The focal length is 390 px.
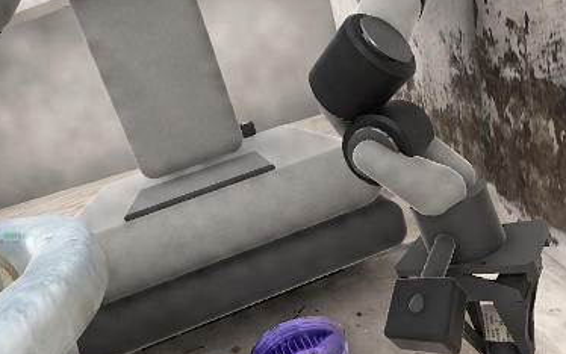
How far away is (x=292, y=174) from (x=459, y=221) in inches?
9.62

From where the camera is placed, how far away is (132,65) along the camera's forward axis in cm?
56.2

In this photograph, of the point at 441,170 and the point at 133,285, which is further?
the point at 133,285

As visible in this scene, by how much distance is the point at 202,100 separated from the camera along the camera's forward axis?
59.1 cm

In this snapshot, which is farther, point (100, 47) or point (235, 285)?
point (100, 47)

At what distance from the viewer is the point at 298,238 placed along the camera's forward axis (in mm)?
497

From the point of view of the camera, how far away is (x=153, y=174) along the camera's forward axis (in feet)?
1.966

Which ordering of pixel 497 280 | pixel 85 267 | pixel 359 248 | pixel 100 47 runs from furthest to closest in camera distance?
pixel 100 47 > pixel 359 248 > pixel 497 280 > pixel 85 267

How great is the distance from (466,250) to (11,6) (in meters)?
0.569

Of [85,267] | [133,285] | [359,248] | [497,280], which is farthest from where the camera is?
[359,248]

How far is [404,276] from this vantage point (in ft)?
1.026

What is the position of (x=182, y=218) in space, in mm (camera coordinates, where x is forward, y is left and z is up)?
(465, 120, -51)

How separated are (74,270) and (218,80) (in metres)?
0.470

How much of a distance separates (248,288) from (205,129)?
10.00 inches

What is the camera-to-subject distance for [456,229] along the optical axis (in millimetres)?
276

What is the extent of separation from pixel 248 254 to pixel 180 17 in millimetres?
349

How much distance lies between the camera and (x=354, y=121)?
0.298m

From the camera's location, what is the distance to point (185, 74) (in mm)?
580

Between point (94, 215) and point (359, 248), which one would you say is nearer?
point (359, 248)

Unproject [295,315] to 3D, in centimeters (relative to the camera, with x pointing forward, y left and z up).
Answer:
(51.1, -1.8, -18.5)

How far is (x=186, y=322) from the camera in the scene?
47.2 cm

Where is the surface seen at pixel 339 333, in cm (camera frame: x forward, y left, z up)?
(42.9, -6.4, -17.6)

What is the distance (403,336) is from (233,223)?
0.273 metres
